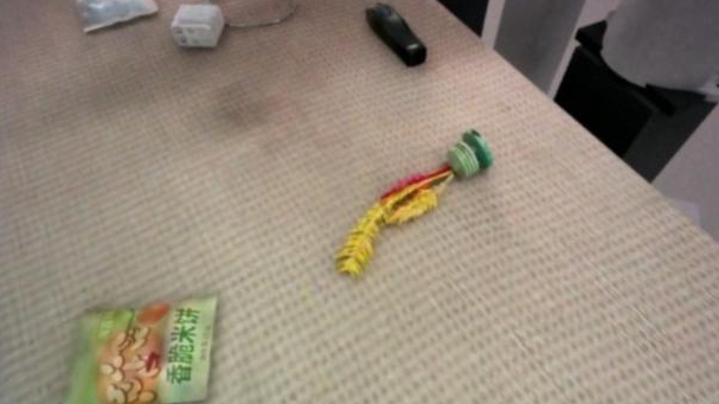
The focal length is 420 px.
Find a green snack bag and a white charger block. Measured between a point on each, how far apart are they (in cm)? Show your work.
Green snack bag: at (174, 367), depth ≈ 31.5 cm
White charger block: at (210, 18), depth ≈ 53.3 cm
Offset in the image plane ≈ 39.7 cm
Depth offset = 53.3 − 31.5 = 21.8 cm
Distance = √(offset in the image plane² + depth offset²) = √(39.7² + 21.8²) = 45.3 cm
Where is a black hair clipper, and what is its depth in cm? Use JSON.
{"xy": [396, 29], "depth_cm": 52.2}
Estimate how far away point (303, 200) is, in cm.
41.9
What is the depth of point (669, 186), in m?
1.350
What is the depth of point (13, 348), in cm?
34.4
